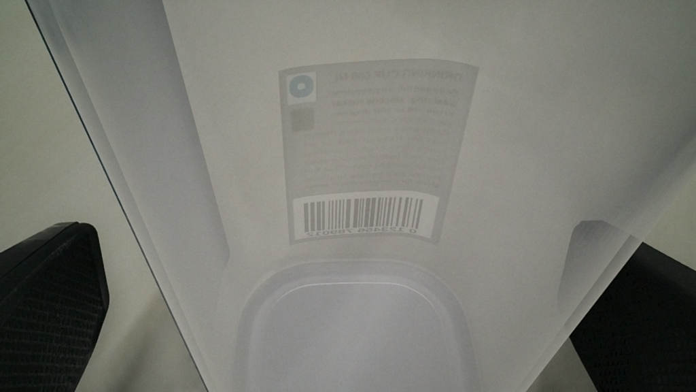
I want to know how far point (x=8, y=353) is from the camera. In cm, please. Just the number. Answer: 8.8
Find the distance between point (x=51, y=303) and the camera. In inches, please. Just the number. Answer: 4.0
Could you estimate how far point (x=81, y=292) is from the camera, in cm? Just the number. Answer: 11.3
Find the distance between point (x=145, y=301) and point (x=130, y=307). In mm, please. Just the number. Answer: 4
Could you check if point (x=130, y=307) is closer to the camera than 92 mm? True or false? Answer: false
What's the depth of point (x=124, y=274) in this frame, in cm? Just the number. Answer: 15.8
